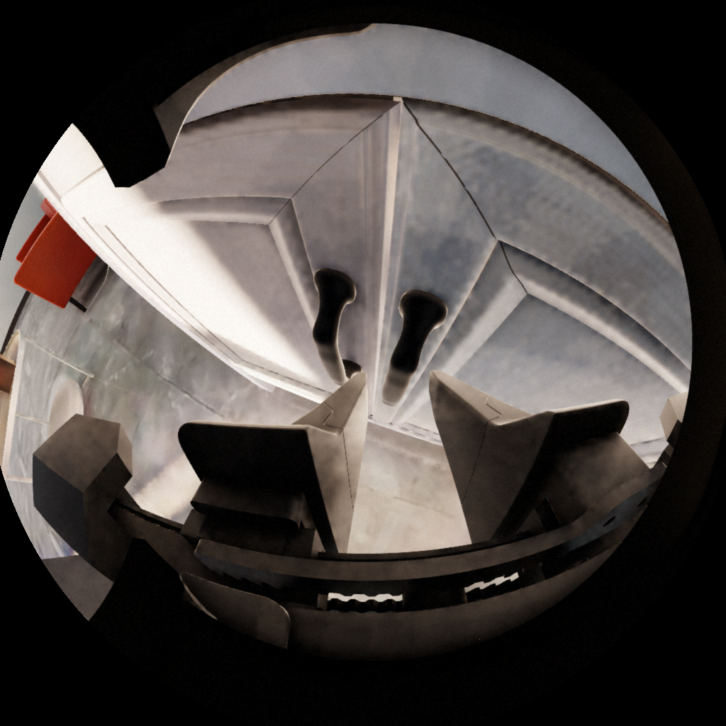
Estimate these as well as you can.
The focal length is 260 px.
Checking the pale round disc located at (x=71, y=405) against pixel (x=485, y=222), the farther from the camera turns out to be the pale round disc located at (x=71, y=405).
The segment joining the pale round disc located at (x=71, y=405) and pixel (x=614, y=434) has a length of 1484 mm.
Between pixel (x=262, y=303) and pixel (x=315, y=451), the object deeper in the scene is pixel (x=262, y=303).
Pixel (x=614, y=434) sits 38 mm from the camera.
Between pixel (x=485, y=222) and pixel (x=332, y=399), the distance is 67 mm.
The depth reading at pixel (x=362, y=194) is 62 mm.
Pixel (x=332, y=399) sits 81 mm from the camera.
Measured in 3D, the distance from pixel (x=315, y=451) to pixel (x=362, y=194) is 65 mm.
